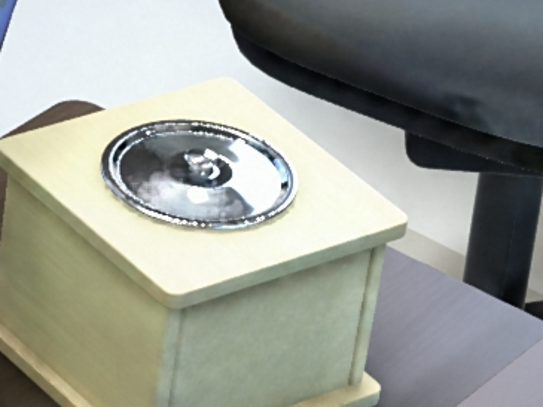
For this image, determine the depth of the spot at pixel column 152, row 274. [meters] I'd estimate 1.84 m.
How far back from the lens is the wooden box at column 281, row 357? [meters] That's 1.92 m.
Depth to the pot lid at column 240, row 183, please. [meters] Estimated at 1.91 m.
Depth of the spot at pixel column 255, row 342 from the viewer? [meters] Approximately 1.90 m.
